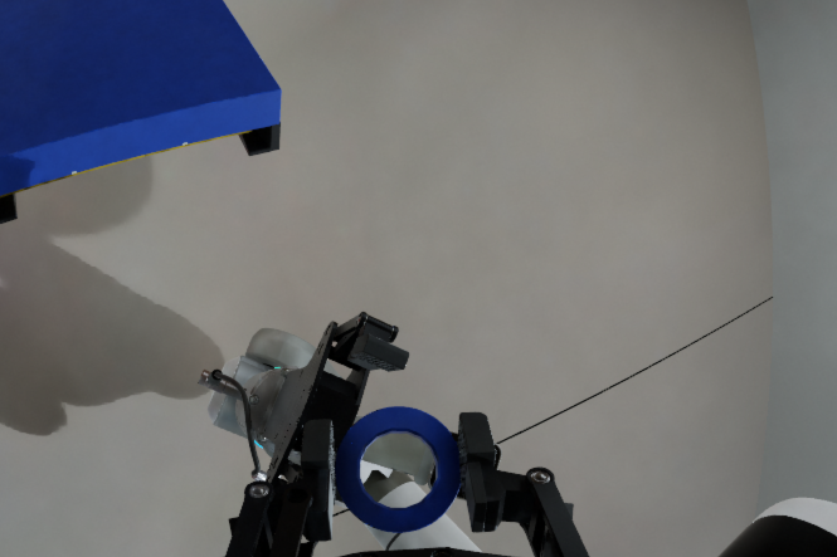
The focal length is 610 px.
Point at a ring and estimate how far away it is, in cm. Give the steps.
Position in the image: (351, 444)
Edge pixels: (397, 406), (397, 533)
Span in pixels = 533 - 406 = 127 px
Actual span: about 3.8 cm
Depth = focal length * actual span / span in pixels = 610 * 3.8 / 127 = 18.3 cm
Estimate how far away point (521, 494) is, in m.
0.15
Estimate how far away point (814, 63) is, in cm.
125.4
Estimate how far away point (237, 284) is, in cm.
89.9
